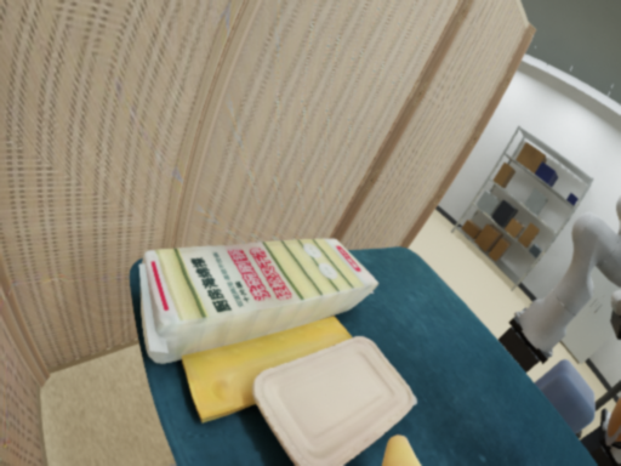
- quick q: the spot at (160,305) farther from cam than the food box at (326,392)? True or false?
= false
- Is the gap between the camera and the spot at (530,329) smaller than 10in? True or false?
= false
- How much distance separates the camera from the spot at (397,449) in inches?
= 8.3
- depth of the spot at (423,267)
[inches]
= 28.4
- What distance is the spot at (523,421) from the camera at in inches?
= 14.9
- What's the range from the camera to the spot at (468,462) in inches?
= 11.1
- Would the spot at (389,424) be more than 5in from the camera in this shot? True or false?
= true
